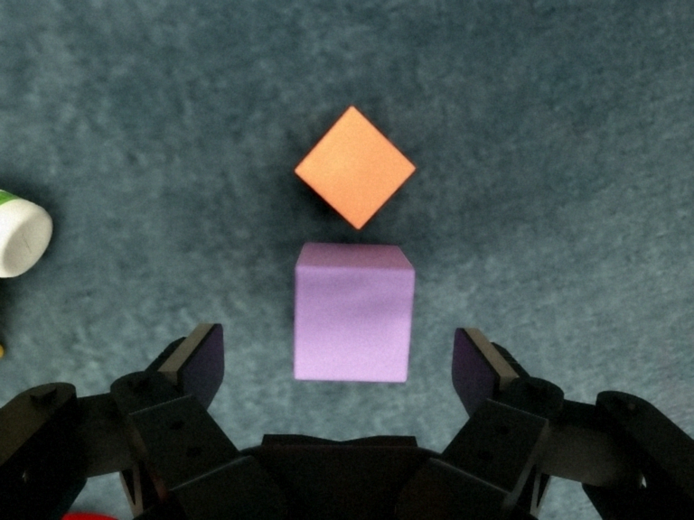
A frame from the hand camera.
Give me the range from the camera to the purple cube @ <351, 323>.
17.6 cm
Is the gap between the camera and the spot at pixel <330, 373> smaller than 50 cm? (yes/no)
yes
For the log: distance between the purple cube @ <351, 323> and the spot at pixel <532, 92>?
14.4 cm
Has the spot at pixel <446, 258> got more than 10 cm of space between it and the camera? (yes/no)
yes
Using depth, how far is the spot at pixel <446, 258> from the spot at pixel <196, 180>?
13.6 cm
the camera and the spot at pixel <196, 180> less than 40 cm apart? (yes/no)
yes
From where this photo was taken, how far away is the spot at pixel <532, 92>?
20.6 cm
